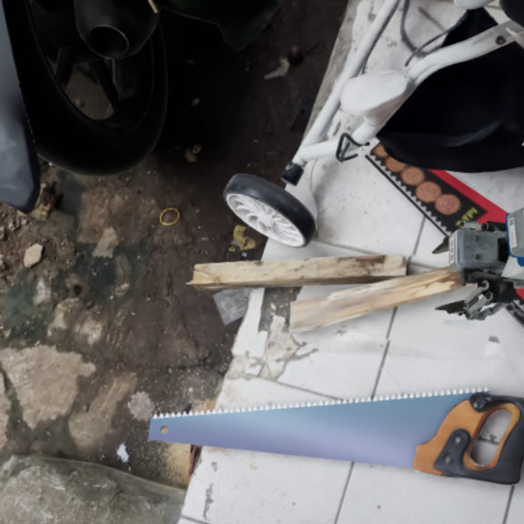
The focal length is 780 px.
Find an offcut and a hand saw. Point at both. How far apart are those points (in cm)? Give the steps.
Offcut: pixel (420, 286), depth ≈ 100.1 cm
Hand saw: pixel (388, 436), depth ≈ 98.4 cm
Difference in the image plane ≈ 19.6 cm
Depth difference = 100.1 - 98.4 = 1.7 cm
Distance = sqrt(difference in the image plane^2 + depth difference^2) = sqrt(19.6^2 + 1.7^2) = 19.7 cm
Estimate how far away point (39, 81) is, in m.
0.970
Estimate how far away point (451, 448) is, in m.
0.958
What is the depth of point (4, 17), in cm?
84.7
